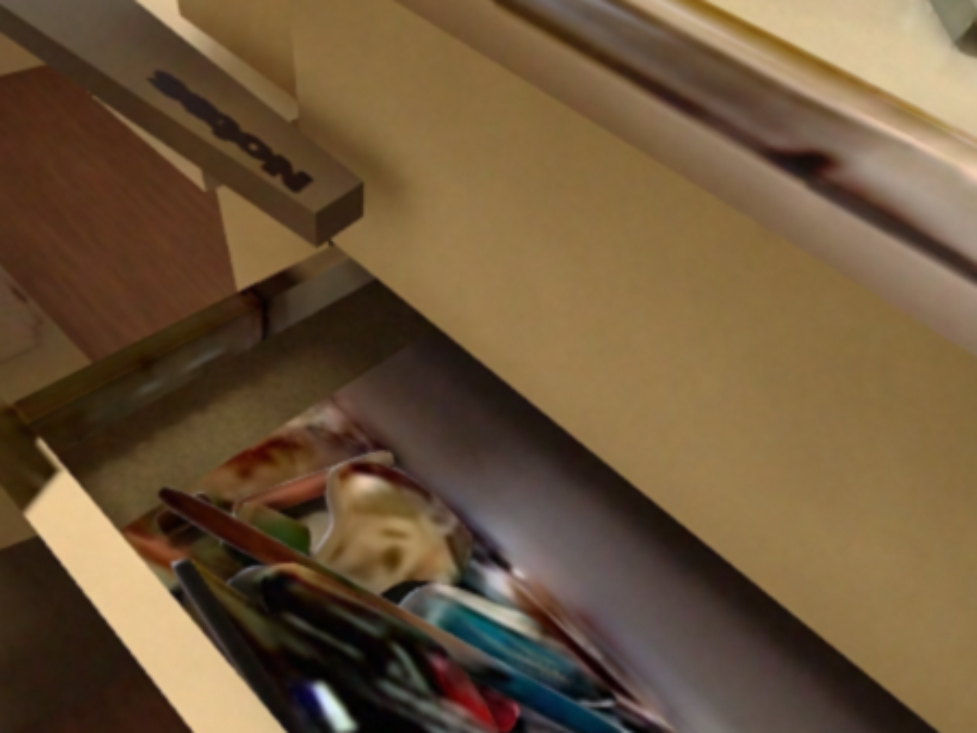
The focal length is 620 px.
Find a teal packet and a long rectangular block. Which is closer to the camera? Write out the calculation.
Teal packet: pixel (529, 649), depth: about 21.0 cm
Long rectangular block: pixel (68, 38), depth: about 23.4 cm
Comparison: 21.0 < 23.4
Answer: teal packet
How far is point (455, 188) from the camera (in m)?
0.208
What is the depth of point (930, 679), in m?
0.187
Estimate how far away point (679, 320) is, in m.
0.177
